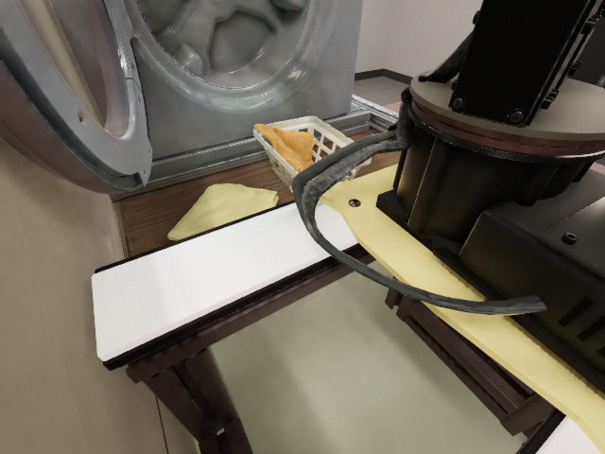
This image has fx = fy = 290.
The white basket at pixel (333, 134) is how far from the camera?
about 407 millimeters

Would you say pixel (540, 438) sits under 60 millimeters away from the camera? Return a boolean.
false

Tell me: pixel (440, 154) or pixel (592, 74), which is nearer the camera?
pixel (440, 154)

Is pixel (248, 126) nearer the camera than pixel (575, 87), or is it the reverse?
pixel (575, 87)

